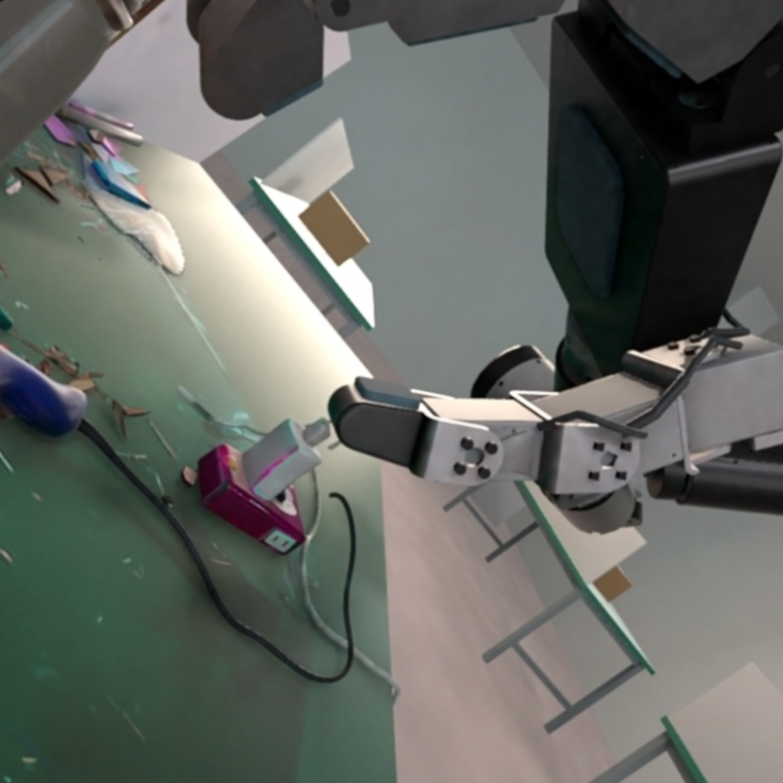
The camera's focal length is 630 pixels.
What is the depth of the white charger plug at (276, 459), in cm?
49.4
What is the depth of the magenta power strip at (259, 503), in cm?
52.7
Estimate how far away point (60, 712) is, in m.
0.270
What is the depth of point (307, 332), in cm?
130.3
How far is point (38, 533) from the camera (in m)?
0.324
